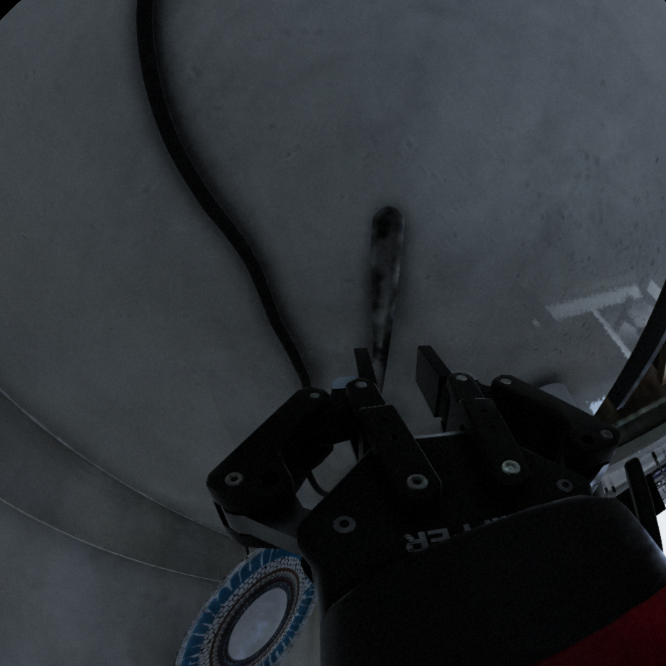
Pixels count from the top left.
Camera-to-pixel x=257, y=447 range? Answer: About 90 mm.
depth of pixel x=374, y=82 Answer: I'd estimate 101 mm.
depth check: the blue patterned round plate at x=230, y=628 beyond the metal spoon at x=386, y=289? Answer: Yes.
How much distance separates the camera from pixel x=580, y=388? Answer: Somewhere near 263 mm.
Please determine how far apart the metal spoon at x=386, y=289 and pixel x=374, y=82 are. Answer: Roughly 99 mm in a straight line.
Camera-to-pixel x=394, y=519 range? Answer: The depth is 66 mm.
